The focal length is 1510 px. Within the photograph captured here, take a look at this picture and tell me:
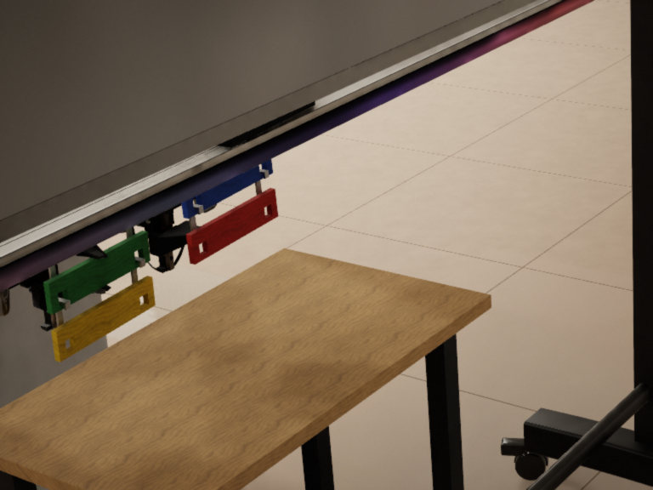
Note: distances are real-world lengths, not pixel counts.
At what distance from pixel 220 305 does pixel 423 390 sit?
1.13 m

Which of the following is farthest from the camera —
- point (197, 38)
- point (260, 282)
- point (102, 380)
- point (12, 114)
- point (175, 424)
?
point (260, 282)

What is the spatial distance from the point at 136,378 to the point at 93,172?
51.8 centimetres

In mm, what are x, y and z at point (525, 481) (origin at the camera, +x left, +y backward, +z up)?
(-364, -2781, -435)

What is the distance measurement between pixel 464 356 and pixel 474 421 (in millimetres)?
282

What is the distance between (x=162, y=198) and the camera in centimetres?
153.4

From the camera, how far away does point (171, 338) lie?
1999mm

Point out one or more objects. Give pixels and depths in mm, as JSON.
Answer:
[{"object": "red slat", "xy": [211, 234], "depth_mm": 1738}, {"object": "yellow slat", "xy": [108, 315], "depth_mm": 1675}, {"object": "desk", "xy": [201, 373], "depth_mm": 1897}, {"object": "green slat", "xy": [124, 259], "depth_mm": 1682}]

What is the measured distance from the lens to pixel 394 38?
1.79 m

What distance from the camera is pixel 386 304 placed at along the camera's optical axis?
2045 mm

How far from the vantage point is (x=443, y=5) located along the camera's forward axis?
6.095ft

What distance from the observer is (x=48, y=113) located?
4.535 ft

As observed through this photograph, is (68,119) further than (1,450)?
No

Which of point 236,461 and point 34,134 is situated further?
point 236,461

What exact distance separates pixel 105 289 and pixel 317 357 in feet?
1.18

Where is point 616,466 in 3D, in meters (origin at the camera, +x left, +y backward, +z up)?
(-0.503, -2.634, -0.385)

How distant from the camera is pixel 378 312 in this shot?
6.633 ft

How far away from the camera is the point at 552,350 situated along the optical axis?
10.690ft
